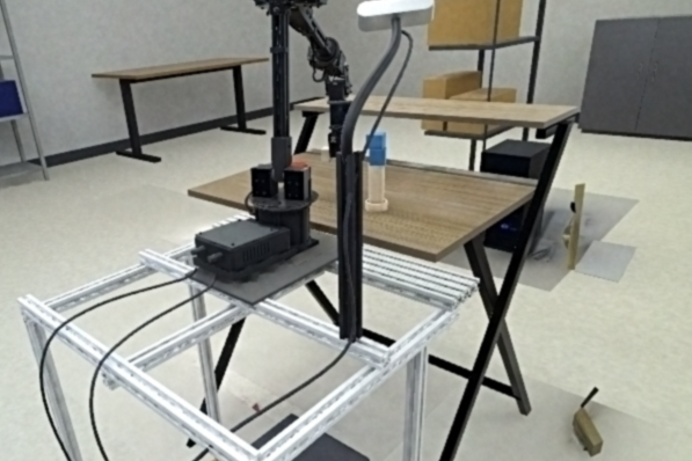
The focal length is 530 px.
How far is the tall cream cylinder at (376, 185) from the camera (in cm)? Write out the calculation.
True size ≈ 7.2 cm
Endpoints: (376, 165), (376, 203)
Size in pixels = 203 - 165 = 38 px
Depth = focal length × true size / size in pixels = 530 × 7.2 / 38 = 100.4 cm
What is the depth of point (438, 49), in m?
2.44
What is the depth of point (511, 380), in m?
1.35
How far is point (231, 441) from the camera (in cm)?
49.9
